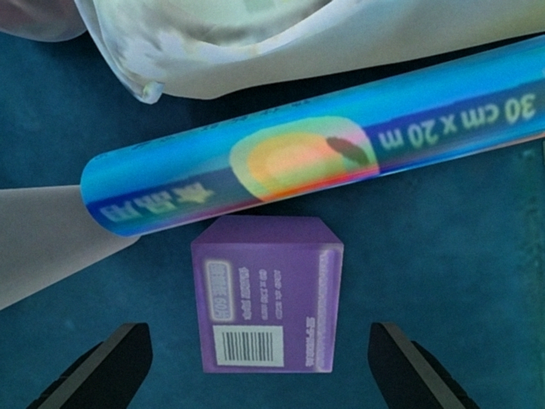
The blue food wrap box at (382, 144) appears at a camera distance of 6.8 centimetres.
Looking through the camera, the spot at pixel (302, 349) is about 8.3 centimetres away.
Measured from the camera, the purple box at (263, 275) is 7.6 centimetres away.
